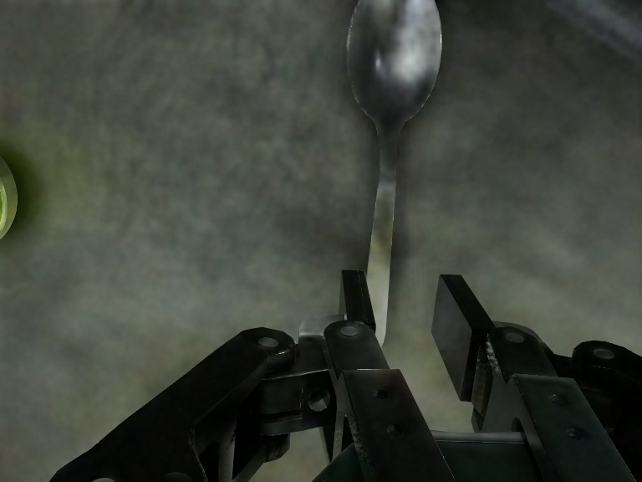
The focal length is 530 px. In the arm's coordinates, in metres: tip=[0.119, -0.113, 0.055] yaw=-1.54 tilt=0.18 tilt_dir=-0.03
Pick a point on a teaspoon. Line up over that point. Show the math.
Teaspoon: pixel (384, 31)
Where the gripper would land: (386, 287)
Gap right in the picture ≈ -0.006 m
Gap up in the picture ≈ 0.088 m
Picture right, in the arm's axes = (cos(yaw), sin(yaw)) = (cos(-1.54), sin(-1.54)) = (0.031, -1.000)
Picture up, in the arm's axes = (-sin(yaw), cos(yaw)) = (1.000, 0.031)
Move = gap right × picture right + gap up × picture up = -0.006 × (0.031, -1.000) + 0.088 × (1.000, 0.031) = (0.088, 0.009) m
New position = tip + move = (0.119, -0.113) + (0.088, 0.009) = (0.207, -0.104) m
Distance to move = √(0.088² + 0.009²) = 0.088 m
Lined up before moving (within 0.02 m)? 0.088 ≥ 0.02, so no
